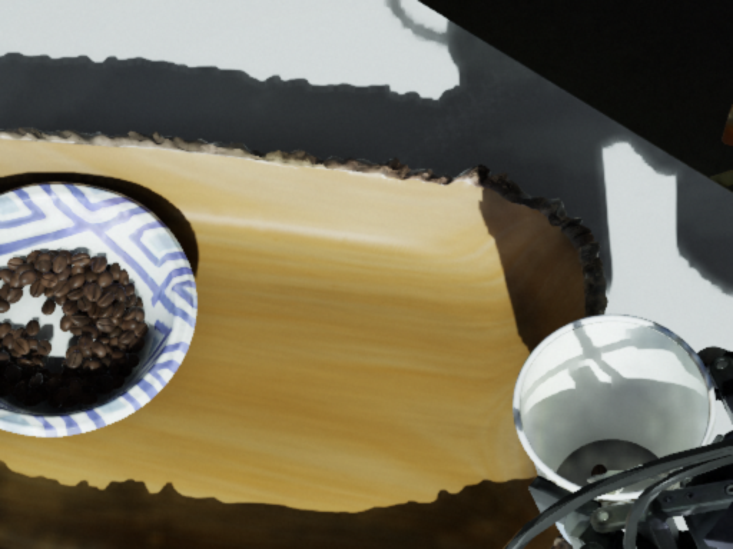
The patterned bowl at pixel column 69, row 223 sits 1.37 m from the camera.
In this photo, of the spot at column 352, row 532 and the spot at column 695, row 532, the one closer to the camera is the spot at column 695, row 532.
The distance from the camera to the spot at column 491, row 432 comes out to 1.34 m.
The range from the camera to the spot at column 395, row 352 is 1.36 m.
